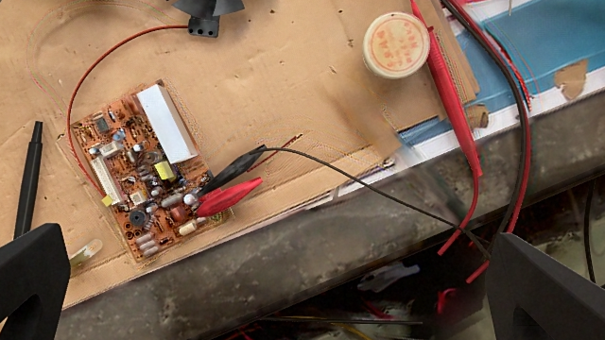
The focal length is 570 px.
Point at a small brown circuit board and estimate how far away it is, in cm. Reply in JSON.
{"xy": [136, 175], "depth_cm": 41.7}
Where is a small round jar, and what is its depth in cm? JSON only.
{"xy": [390, 50], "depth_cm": 37.3}
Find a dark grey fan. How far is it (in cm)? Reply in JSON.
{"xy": [205, 8], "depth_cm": 40.5}
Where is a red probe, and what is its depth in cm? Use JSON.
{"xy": [450, 105], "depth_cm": 40.3}
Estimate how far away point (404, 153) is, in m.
0.418
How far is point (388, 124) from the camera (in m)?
0.414
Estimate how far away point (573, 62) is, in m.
0.415
